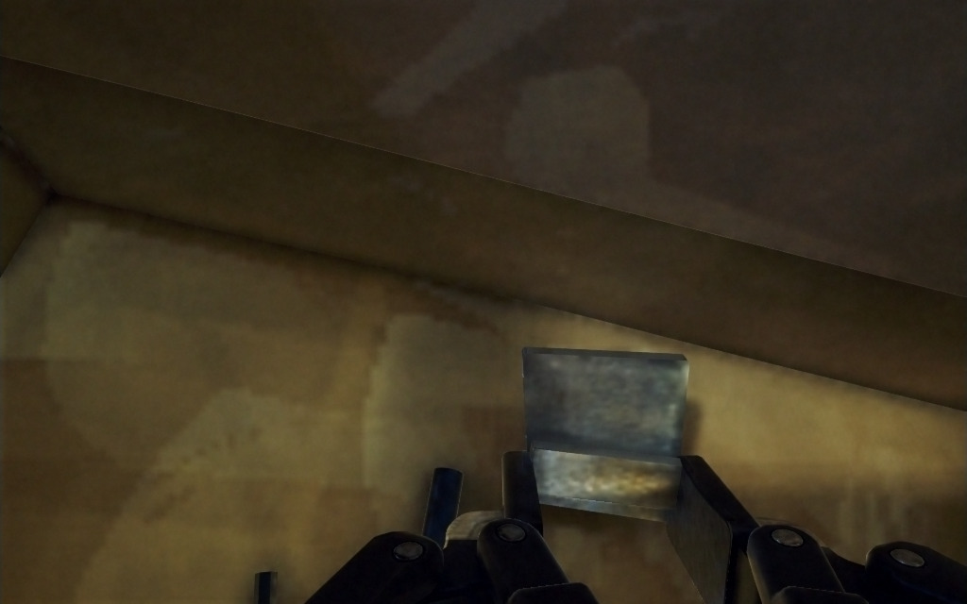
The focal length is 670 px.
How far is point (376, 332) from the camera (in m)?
0.200
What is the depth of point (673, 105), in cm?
11.6
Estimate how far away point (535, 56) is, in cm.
11.2
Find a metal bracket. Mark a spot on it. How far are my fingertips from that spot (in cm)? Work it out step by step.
Where the fingertips would meet: pixel (598, 488), depth ~ 16.5 cm
Metal bracket: pixel (636, 418), depth ~ 15.7 cm
Ahead = object depth - fingertip depth = 15.7 - 16.5 = -0.8 cm
Right of the fingertips ~ 0.7 cm
Down from the fingertips ~ -1.9 cm
Total distance = sqrt(ahead**2 + right**2 + down**2) = sqrt((-0.8)**2 + 0.7**2 + (-1.9)**2) = 2.2 cm
